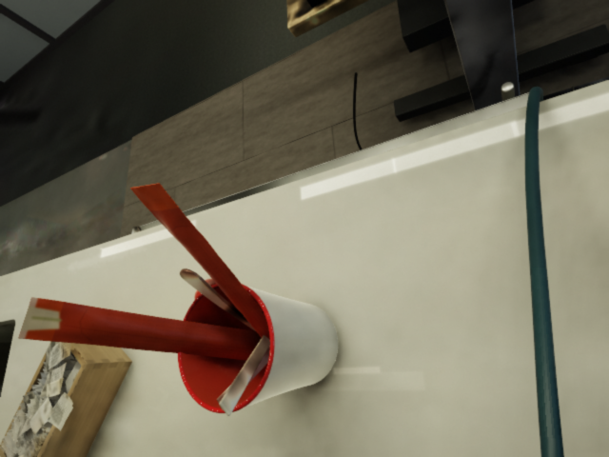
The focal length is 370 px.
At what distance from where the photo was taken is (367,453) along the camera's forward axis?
0.976ft

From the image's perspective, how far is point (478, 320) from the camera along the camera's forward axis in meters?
0.282

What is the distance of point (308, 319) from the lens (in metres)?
0.300

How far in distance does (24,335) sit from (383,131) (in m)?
1.308

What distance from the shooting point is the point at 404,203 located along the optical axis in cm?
33.7

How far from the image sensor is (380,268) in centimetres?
33.3

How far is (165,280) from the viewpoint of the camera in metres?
0.481

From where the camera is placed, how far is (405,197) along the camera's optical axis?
0.338m

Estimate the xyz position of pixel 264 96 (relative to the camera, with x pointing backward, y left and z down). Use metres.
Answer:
(-1.768, 0.195, -0.636)

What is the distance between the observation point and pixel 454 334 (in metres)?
0.287

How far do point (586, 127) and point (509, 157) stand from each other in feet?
0.178

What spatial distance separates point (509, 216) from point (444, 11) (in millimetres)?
1144

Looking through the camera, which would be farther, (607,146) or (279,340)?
(607,146)

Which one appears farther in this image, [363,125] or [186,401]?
[363,125]

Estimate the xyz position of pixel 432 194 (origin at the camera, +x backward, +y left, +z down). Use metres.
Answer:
(-0.326, -0.114, -0.030)

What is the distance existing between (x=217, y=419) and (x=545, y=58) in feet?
4.106

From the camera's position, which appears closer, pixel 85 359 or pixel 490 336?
pixel 490 336
